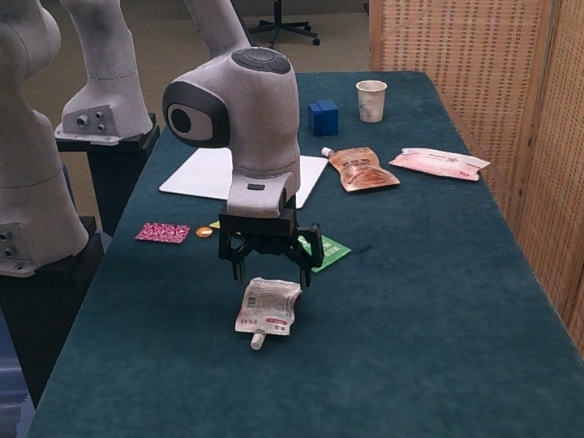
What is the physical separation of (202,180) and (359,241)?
1.251 ft

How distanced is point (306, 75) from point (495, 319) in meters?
1.14

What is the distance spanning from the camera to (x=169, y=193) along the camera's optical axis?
128.9 cm

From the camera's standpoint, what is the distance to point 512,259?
1068 millimetres

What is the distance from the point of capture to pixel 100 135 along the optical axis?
4.848 ft

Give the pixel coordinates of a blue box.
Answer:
(324, 113)

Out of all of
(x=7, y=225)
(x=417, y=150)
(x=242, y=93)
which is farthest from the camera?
(x=417, y=150)

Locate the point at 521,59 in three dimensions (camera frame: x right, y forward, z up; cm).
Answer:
(64.7, 182.8, 45.0)

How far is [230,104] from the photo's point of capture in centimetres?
76.9

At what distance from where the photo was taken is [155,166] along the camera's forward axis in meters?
1.40

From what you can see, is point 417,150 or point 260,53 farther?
point 417,150

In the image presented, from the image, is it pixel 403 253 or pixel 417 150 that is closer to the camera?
pixel 403 253

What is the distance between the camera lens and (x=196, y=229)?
1.18 meters

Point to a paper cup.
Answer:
(368, 94)

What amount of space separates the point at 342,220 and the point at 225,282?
0.27 metres

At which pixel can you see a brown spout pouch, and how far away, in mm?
(356, 172), 1303 mm

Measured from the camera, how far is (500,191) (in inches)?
80.53

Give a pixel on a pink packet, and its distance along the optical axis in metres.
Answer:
[173,230], 1.167 metres

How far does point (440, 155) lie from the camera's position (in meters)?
1.37

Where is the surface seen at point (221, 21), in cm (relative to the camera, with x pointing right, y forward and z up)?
(-9.3, 85.2, 26.0)

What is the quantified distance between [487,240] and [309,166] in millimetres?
418
